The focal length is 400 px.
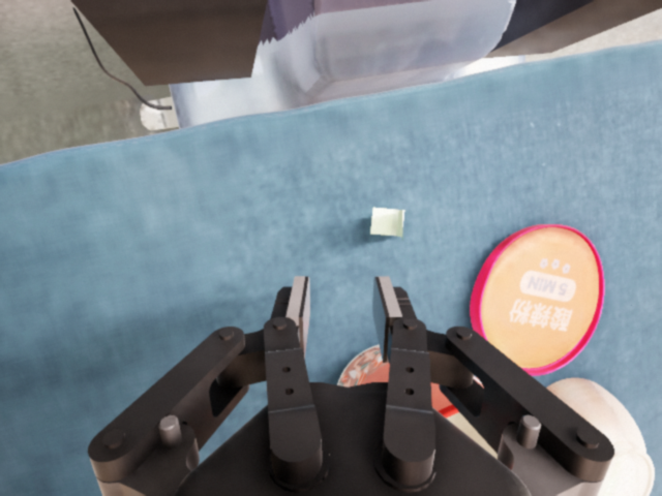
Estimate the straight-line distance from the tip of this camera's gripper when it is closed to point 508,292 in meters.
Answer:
0.180

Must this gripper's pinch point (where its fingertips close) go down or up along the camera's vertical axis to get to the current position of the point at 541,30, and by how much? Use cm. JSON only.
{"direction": "up", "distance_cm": 31.0}

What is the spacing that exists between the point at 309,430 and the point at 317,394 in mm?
22

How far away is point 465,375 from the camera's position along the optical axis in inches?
5.58

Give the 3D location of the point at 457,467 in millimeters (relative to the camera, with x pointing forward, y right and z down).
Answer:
(95, 30, 53)

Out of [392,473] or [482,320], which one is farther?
[482,320]

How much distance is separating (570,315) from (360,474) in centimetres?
30.0

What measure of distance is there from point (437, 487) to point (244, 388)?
0.260 feet

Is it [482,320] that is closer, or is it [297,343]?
[297,343]

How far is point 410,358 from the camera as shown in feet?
0.403

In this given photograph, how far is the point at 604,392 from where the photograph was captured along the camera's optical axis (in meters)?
0.341

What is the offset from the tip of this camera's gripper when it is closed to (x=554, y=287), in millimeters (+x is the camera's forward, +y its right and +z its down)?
(131, 174, 7)

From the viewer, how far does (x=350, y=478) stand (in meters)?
0.093

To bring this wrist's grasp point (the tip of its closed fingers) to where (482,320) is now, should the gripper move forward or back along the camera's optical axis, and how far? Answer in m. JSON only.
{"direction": "forward", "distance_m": 0.119}

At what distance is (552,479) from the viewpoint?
0.099 m

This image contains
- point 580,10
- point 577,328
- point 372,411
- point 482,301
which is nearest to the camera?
point 372,411

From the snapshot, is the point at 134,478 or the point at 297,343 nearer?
the point at 134,478

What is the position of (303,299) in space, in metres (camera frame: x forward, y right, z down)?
(0.167, -0.011, 0.021)

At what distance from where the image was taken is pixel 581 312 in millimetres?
329

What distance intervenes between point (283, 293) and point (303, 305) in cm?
1.9

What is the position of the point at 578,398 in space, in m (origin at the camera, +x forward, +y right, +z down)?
(0.328, 0.205, 0.124)

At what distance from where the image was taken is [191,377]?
0.122m

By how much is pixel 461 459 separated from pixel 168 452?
76 millimetres

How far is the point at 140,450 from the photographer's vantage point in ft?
0.333

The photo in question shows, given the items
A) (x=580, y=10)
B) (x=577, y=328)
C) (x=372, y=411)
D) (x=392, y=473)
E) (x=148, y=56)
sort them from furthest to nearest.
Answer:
(x=580, y=10)
(x=148, y=56)
(x=577, y=328)
(x=372, y=411)
(x=392, y=473)

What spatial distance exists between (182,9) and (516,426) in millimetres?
359

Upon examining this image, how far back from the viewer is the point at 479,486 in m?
0.091
